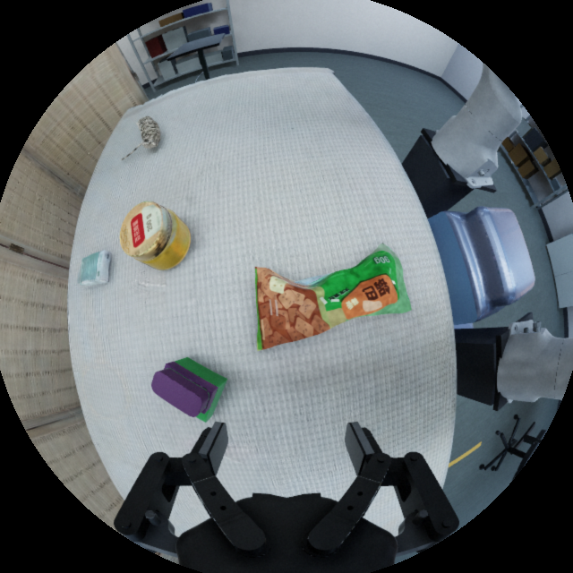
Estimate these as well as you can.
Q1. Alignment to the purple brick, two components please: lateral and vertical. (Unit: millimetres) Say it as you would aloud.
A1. left by one hundred eighteen millimetres; up by four millimetres

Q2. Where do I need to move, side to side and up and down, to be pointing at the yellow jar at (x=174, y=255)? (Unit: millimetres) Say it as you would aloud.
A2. left by one hundred forty-eight millimetres; up by one hundred forty-six millimetres

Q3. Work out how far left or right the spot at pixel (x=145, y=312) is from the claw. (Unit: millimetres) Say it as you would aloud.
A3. left by two hundred eleven millimetres

